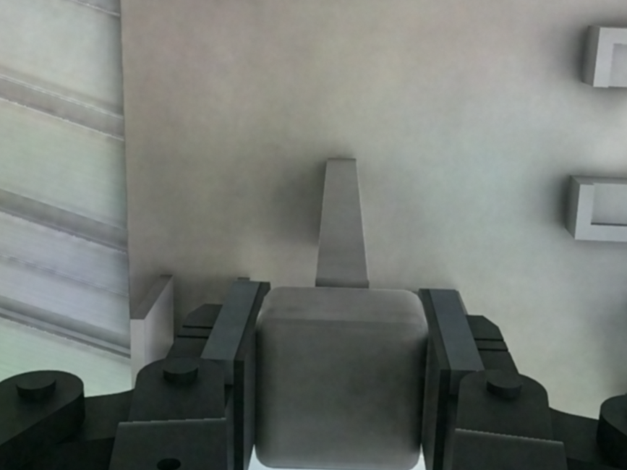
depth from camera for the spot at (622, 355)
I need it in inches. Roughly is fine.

About 11 in

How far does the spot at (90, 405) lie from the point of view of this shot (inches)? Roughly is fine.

About 5 in

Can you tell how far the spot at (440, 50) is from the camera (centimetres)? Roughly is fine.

About 26 cm

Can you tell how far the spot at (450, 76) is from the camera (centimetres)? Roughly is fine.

About 26 cm

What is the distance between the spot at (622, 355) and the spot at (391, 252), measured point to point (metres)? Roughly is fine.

About 0.09 m

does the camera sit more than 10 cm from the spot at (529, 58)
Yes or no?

Yes

